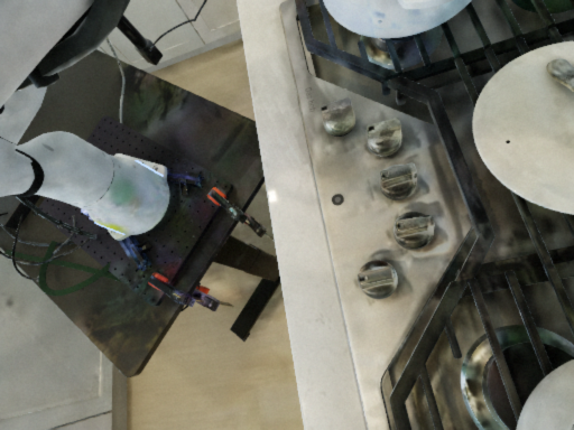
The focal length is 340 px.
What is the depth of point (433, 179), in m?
0.428
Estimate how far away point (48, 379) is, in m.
1.125
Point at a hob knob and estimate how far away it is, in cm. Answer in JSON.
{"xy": [396, 180], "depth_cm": 40.4}
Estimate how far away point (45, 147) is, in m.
0.525
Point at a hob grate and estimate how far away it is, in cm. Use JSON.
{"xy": [497, 281], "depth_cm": 35.9}
